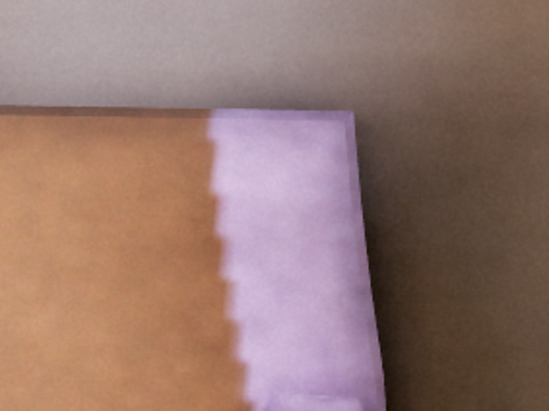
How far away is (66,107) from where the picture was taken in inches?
3.55

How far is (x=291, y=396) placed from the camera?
0.287 feet

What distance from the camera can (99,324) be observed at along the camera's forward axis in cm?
8.9

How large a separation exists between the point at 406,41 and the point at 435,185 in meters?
0.016

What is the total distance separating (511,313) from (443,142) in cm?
2.1

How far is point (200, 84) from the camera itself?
0.306ft

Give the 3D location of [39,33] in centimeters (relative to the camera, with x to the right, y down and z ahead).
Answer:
(-2.6, -1.9, 9.3)

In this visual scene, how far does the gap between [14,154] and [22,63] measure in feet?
0.038

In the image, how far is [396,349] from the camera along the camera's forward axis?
94 mm

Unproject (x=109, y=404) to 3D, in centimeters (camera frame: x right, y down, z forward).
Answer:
(-1.8, 2.2, 8.9)

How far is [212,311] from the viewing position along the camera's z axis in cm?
8.9

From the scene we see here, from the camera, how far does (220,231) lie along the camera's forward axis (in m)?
0.089

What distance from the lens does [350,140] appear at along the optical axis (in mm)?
89

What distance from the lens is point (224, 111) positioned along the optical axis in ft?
0.294

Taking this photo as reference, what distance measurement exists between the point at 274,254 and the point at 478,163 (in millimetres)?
25

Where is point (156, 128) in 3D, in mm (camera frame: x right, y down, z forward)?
(-13, -8, 88)
